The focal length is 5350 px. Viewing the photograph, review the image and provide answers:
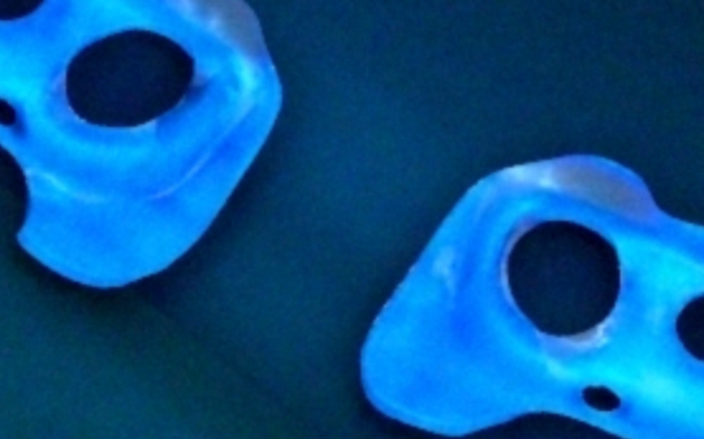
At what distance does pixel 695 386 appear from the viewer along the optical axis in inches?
49.23

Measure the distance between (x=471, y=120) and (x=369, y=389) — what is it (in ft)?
0.301

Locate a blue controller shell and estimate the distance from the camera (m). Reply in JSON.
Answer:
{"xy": [110, 237], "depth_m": 1.281}

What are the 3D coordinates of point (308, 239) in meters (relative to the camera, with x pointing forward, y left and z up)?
(1.289, 0.010, -0.005)

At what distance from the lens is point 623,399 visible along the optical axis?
1.251 meters

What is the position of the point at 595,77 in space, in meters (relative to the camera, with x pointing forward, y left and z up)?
(1.318, -0.060, 0.035)

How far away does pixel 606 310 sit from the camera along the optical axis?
128.3 centimetres

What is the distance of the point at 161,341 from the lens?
50.07 inches

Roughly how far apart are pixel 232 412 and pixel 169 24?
0.331 ft

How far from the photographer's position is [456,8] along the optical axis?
1.327 m

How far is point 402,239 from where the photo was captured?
50.81 inches

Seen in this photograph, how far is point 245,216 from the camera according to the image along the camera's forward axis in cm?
129.2

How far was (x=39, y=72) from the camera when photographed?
128.7cm

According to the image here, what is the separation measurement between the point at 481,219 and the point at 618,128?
49mm
